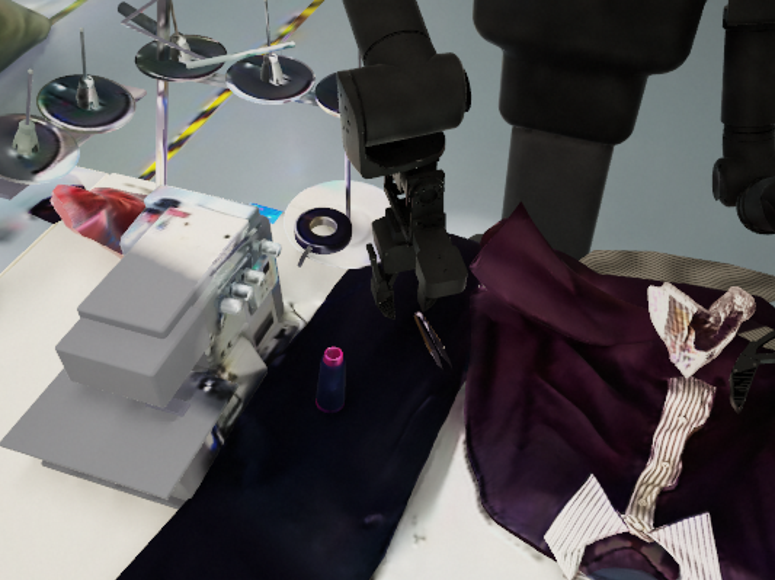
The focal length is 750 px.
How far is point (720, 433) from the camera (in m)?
1.021
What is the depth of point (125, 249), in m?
0.991
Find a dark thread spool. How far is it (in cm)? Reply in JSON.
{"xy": [330, 369], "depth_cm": 94.6}
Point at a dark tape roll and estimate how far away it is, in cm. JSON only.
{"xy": [322, 246], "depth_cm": 110.0}
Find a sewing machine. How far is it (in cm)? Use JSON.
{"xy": [156, 393], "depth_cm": 84.5}
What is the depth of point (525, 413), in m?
1.032
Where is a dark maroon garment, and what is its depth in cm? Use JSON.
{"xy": [577, 310], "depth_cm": 108.8}
